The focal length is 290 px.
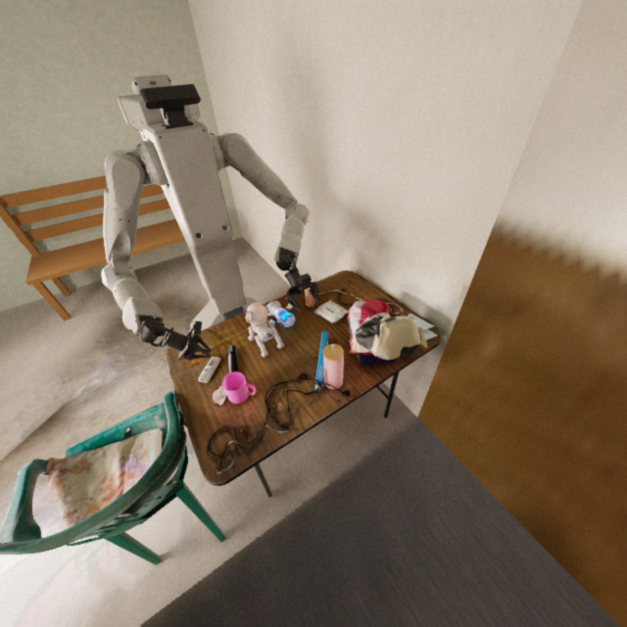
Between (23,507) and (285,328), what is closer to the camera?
(23,507)

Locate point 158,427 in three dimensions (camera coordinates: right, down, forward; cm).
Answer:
(-66.1, 48.6, 123.0)

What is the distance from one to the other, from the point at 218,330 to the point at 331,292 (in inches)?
24.23

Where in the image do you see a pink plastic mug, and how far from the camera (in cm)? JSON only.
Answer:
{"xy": [237, 394], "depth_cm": 105.1}

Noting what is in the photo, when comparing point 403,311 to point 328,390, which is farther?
point 403,311

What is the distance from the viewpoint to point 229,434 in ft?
3.309

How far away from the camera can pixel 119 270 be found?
3.860 ft

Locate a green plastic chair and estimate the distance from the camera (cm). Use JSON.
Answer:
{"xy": [14, 533], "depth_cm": 76.1}

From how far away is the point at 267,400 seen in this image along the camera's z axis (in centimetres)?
110.2

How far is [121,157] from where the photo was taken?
1.023m

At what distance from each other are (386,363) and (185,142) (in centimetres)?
113.0

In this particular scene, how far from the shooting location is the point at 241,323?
4.664 ft

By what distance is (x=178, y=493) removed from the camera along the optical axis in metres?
1.080

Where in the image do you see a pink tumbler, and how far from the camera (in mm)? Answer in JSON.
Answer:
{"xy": [332, 373], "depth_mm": 1049}

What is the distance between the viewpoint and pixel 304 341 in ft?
4.318

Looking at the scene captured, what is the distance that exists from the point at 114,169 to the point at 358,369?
1.169 metres

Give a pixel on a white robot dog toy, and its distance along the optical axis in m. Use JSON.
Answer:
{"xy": [253, 313], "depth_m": 1.196}

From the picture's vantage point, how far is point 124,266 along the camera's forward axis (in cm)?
120.0

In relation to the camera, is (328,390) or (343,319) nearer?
(328,390)

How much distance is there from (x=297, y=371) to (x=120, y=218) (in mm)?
909

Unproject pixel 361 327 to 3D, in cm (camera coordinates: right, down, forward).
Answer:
(18.8, 5.6, 114.2)
